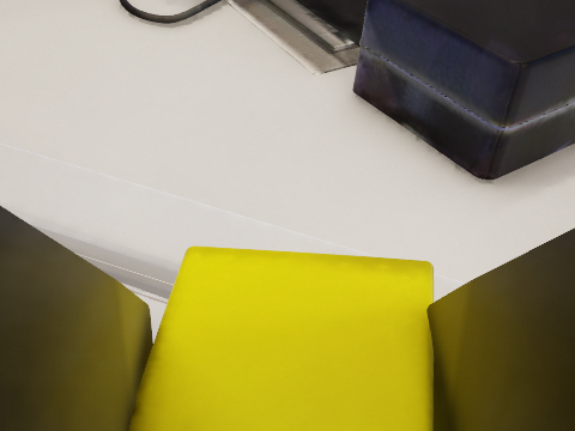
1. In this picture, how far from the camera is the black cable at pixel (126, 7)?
54.0 cm
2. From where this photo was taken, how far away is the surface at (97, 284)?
6.1 cm
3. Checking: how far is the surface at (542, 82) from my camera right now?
38.0 cm
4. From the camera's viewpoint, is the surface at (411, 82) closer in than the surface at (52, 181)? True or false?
False
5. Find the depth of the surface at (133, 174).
39.4 cm
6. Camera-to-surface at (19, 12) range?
53.4 cm
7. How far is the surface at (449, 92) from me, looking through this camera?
40.4 cm
